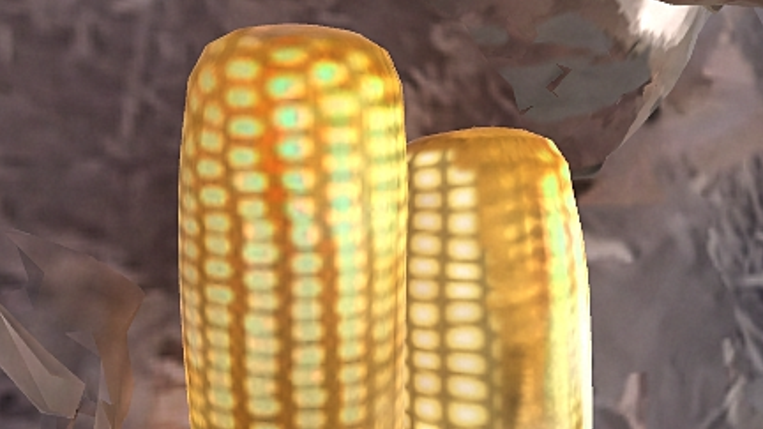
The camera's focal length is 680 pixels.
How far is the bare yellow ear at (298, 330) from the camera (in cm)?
15.9
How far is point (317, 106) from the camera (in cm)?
14.0
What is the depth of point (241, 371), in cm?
14.9
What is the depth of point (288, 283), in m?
0.144
